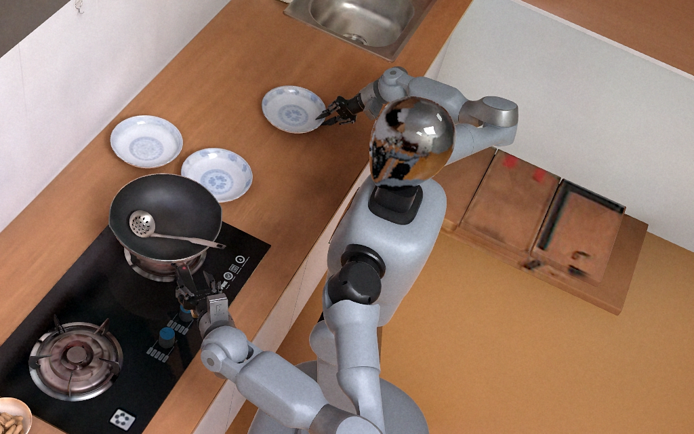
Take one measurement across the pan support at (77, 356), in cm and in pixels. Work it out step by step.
Actual span ≈ 19.1 cm
Edges: (35, 353), (118, 360)
Span in the image = √((118 − 35)² + (360 − 353)²) = 83 px
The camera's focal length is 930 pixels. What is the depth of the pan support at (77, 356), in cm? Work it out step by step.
Depth = focal length × actual span ÷ span in the image = 930 × 19.1 ÷ 83 = 214.0 cm
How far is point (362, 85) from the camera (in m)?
3.053
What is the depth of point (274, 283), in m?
2.482
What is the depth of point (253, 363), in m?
1.893
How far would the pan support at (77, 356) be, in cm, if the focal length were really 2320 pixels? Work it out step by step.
Depth = focal length × actual span ÷ span in the image = 2320 × 19.1 ÷ 83 = 533.9 cm
